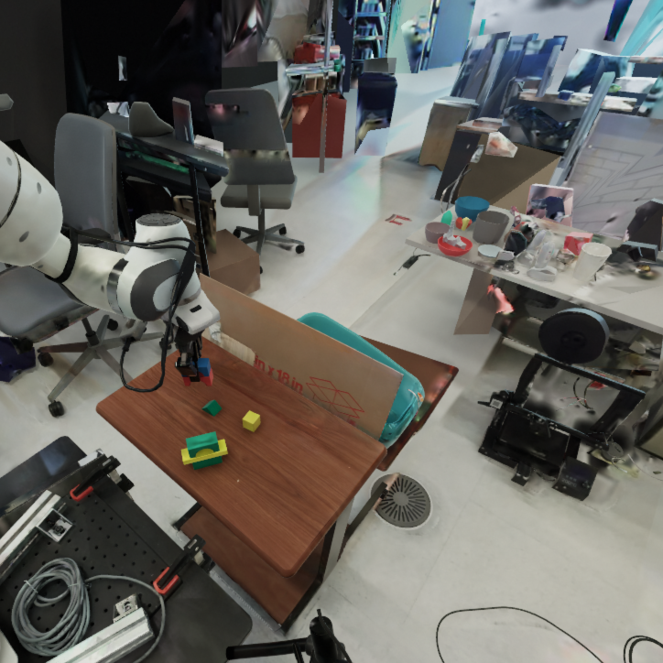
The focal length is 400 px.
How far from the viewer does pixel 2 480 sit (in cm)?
71.8

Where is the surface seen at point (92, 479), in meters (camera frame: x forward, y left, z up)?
(0.715, 0.491, -0.305)

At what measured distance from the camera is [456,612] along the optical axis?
127.5 centimetres

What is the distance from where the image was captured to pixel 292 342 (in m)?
0.952

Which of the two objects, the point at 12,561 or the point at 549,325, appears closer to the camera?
the point at 12,561

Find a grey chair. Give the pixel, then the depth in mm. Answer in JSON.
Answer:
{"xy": [18, 298], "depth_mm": 1441}

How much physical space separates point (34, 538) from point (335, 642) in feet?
1.919

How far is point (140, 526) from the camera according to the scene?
688mm

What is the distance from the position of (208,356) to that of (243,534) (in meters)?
0.494

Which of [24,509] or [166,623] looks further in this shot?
[24,509]

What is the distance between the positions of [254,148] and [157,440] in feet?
6.367

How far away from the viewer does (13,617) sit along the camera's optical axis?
0.513m

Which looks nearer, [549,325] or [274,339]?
[274,339]

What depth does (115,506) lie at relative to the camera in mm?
710

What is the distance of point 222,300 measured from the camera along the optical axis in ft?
3.416

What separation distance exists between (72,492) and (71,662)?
0.301 metres

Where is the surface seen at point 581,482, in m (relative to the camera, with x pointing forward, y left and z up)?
(1.654, -0.910, -0.601)

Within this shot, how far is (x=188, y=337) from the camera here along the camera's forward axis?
0.737 meters
